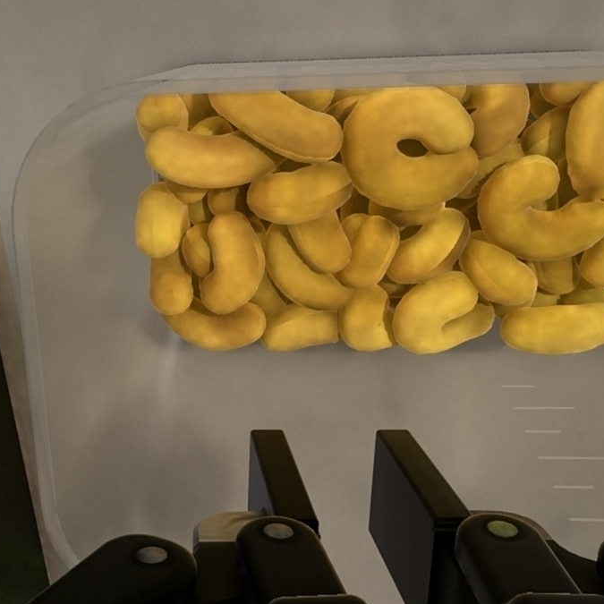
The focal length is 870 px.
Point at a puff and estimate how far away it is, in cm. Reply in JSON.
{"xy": [240, 237], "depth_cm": 24.9}
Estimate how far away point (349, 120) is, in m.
0.230
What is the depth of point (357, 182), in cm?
23.6
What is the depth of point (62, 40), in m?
0.279
